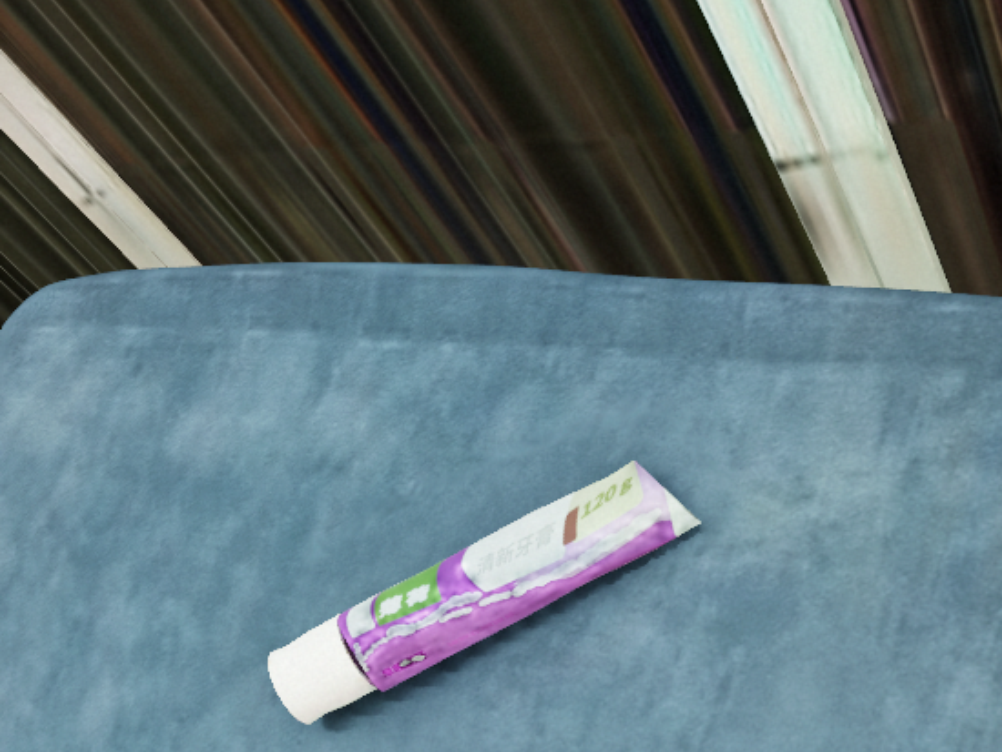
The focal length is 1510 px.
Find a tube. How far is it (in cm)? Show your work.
Pixel: (640, 519)
Edge pixels: (494, 531), (536, 611)
Size in the image = √((536 − 494)² + (611 − 531)²) = 90 px
True size ≈ 3.5 cm
Depth = focal length × true size ÷ size in the image = 1510 × 3.5 ÷ 90 = 58.7 cm
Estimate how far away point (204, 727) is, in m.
0.618
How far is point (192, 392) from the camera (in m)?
0.745
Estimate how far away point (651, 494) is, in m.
0.569
